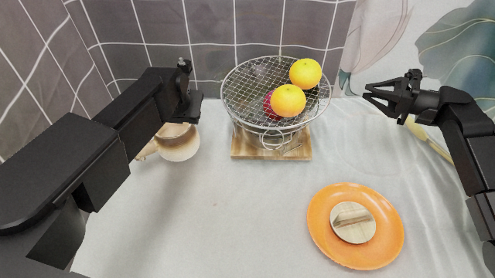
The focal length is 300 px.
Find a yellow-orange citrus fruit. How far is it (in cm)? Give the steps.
Position in the image: (304, 79)
Endpoints: (289, 74), (321, 74)
Apparent size = 321 - 289 = 32 px
Physical size ≈ 7.2 cm
Depth = focal length * physical size / apparent size = 300 * 7.2 / 32 = 67.5 cm
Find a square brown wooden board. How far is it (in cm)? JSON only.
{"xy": [253, 152], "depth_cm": 77.4}
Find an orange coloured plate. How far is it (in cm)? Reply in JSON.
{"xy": [366, 257], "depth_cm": 61.3}
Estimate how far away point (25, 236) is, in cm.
30.6
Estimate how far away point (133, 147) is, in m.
0.463
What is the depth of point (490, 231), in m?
0.508
